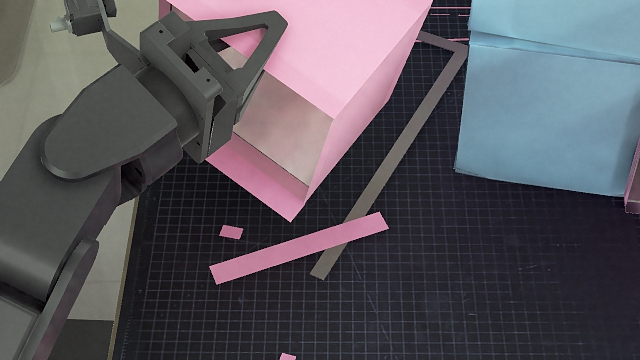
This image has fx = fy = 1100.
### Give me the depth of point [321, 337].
872 mm

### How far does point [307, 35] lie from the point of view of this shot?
771 mm

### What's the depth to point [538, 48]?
865 mm

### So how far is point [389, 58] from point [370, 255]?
203 mm

